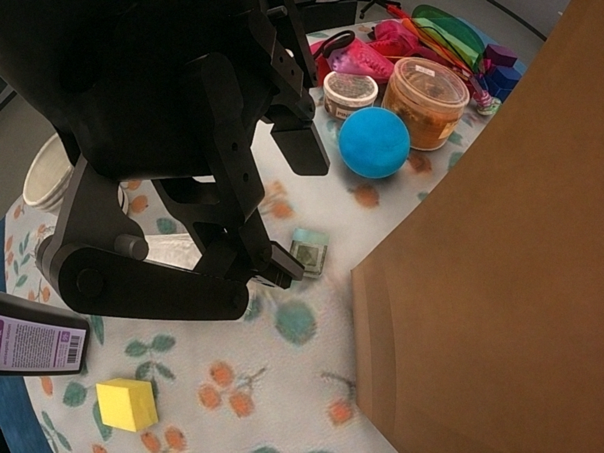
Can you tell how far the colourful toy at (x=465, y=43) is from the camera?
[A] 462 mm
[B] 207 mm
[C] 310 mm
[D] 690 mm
B
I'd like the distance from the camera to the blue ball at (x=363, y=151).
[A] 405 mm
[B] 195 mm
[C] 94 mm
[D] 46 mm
B
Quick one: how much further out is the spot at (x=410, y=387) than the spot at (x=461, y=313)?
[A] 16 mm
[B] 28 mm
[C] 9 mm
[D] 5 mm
B
